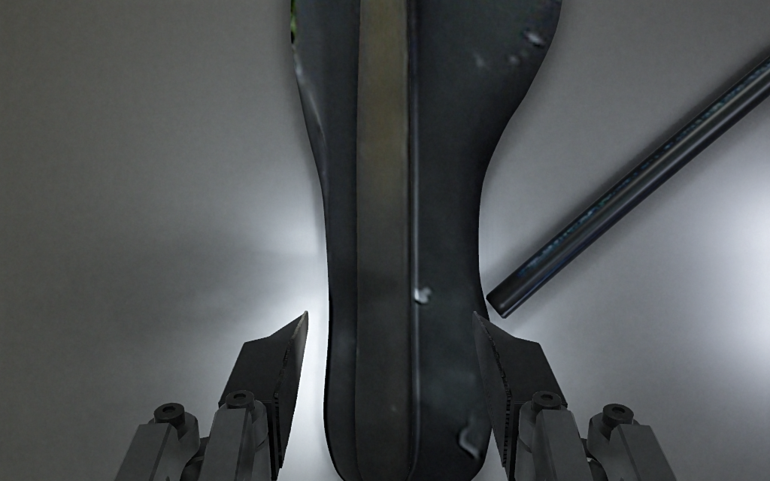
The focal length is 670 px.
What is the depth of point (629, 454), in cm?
10.9
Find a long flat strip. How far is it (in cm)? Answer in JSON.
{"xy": [378, 64], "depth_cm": 21.7}
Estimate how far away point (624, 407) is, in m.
0.13
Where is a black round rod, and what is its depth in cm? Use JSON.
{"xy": [653, 176], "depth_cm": 21.8}
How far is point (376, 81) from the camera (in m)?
0.22
